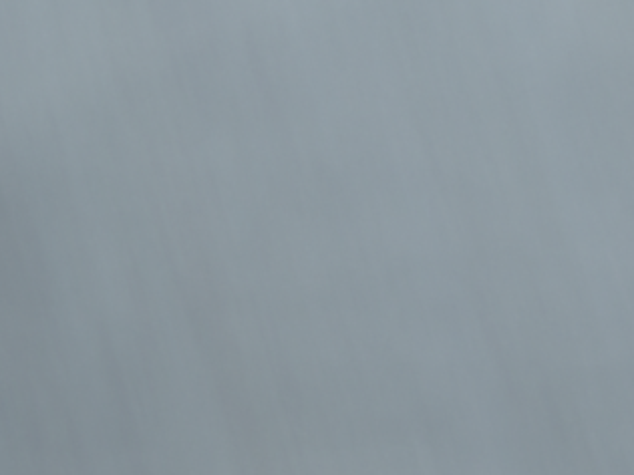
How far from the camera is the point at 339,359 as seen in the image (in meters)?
0.121

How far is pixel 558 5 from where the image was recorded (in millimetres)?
121

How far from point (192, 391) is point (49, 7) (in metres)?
0.059

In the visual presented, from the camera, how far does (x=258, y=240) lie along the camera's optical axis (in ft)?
0.398

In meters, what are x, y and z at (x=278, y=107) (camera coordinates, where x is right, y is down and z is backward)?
(-0.005, -0.019, -0.122)

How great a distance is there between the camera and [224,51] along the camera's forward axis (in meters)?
0.122

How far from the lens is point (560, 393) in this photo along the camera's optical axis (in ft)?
0.393

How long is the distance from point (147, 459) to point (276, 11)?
66 mm

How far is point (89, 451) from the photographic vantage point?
12.1 cm

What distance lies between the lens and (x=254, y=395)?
0.121 m

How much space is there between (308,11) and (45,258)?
52mm

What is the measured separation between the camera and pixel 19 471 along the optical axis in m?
0.121

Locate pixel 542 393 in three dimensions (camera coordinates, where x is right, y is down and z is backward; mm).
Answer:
(32, 22, -120)

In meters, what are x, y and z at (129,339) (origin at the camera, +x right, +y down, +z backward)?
(-0.026, 0.014, -0.122)

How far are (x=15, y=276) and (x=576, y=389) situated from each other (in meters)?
0.081

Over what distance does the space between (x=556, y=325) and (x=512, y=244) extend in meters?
0.013

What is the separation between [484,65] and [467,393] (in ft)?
0.153

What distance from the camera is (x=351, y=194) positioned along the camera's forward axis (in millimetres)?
121
